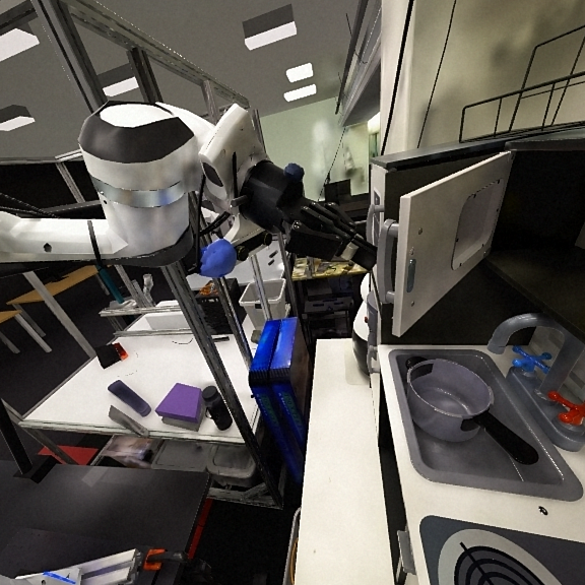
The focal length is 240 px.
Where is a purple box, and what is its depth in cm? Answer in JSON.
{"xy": [190, 400], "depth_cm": 124.6}
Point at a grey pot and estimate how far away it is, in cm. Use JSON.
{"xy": [446, 400], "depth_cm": 47.9}
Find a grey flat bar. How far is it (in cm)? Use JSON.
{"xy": [120, 419], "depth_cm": 128.4}
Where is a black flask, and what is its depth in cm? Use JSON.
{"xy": [209, 399], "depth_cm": 105.8}
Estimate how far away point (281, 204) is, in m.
0.271
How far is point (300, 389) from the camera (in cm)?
116.9
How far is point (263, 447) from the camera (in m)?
1.561
